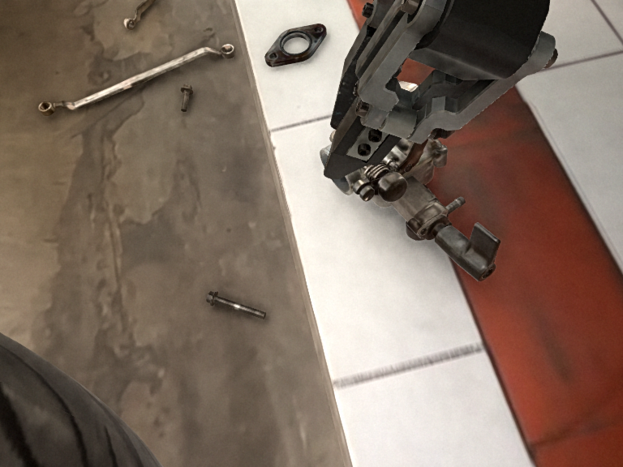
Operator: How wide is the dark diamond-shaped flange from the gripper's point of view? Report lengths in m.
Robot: 0.050 m.
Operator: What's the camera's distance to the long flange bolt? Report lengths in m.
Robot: 0.349 m.
